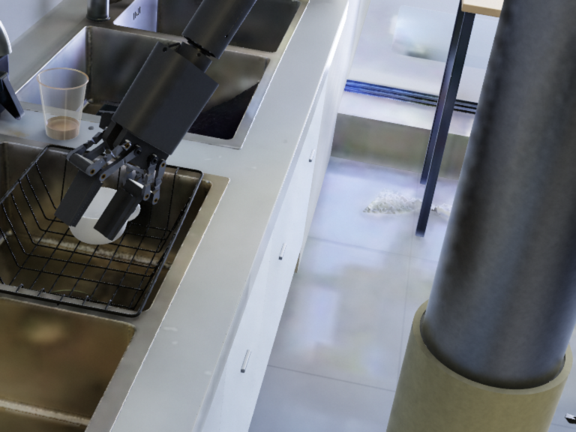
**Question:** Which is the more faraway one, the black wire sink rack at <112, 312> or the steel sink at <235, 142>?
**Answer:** That's the steel sink.

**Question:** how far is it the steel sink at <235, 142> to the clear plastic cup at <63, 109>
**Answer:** Estimated: 0.28 metres.

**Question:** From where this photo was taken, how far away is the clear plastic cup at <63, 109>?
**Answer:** Roughly 1.42 metres.

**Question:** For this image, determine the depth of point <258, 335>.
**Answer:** Close to 1.74 metres.

